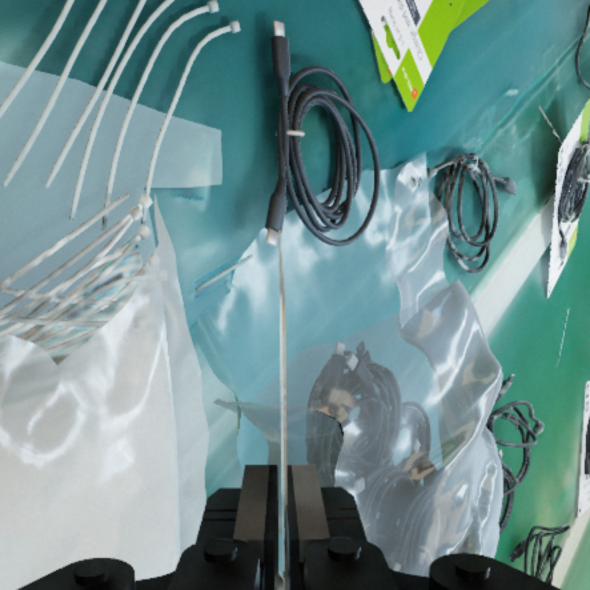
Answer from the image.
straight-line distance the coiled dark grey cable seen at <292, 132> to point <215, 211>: 2.4 inches
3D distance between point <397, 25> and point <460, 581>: 17.7 inches
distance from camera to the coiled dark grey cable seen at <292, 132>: 15.9 inches
